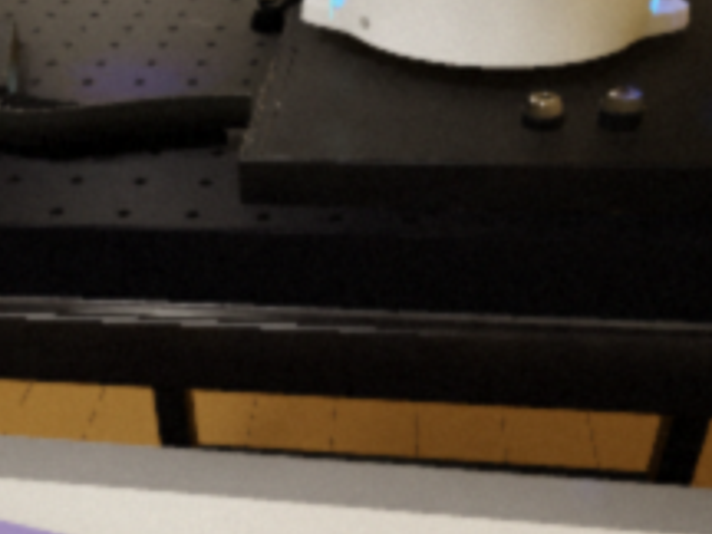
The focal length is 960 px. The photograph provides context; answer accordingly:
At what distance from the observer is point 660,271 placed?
39.2 centimetres

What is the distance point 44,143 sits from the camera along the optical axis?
1.422ft

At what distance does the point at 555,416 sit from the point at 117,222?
1.165 metres

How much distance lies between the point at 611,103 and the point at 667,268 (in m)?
0.073

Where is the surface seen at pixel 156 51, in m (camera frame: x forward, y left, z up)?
(0.575, 0.121, 0.128)

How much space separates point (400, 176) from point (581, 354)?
0.103 m

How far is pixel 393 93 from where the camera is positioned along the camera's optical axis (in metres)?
0.454

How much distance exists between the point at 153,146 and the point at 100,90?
94 millimetres

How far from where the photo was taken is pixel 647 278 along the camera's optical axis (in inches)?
15.50

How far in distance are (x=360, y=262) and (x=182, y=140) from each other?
0.115 metres

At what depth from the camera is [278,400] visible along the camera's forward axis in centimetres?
148.4

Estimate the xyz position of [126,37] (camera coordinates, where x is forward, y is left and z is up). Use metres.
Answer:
(0.597, 0.145, 0.141)

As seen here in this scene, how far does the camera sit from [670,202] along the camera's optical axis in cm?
39.8

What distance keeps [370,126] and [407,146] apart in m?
0.025

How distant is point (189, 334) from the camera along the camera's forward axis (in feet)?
1.338

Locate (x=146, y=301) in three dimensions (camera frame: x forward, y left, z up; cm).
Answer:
(41.2, 9.3, -1.5)

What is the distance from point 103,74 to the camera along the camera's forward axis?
0.544m

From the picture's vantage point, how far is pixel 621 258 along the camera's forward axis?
39.0 centimetres
